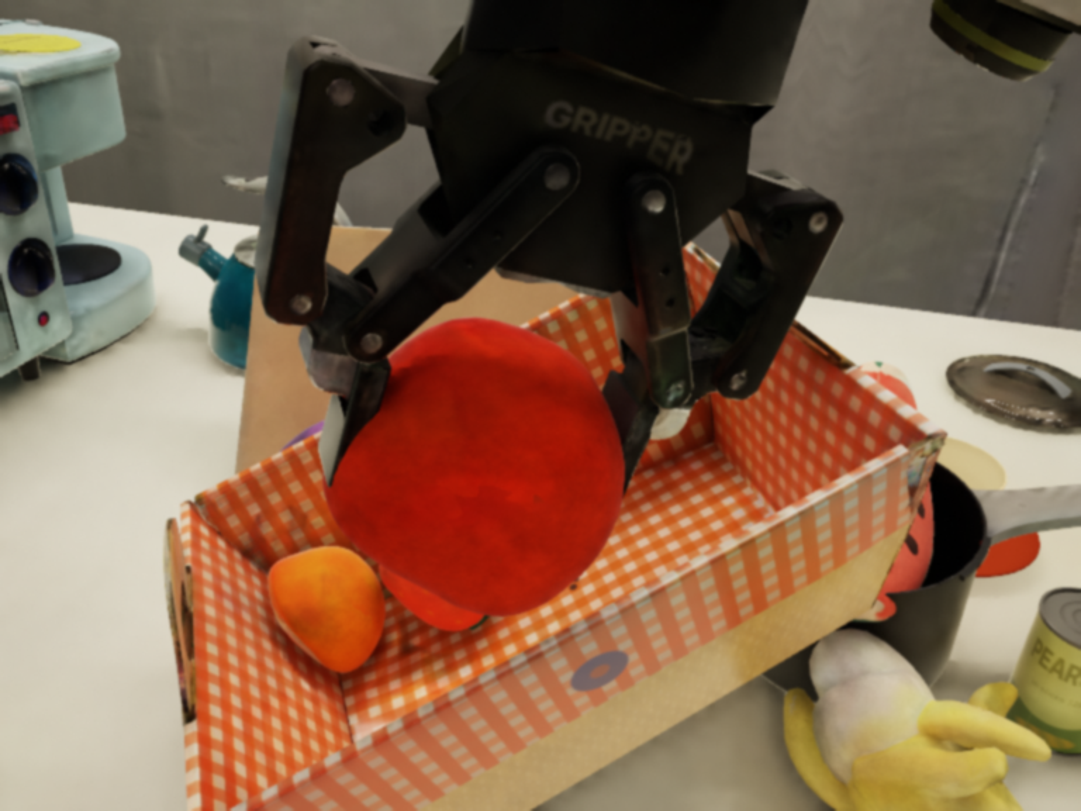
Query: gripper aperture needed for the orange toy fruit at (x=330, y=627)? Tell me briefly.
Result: 4.6 centimeters wide.
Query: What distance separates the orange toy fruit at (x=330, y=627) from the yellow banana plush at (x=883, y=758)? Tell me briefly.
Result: Around 22.5 centimeters.
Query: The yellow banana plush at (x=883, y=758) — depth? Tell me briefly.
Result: Somewhere near 37.0 centimeters.
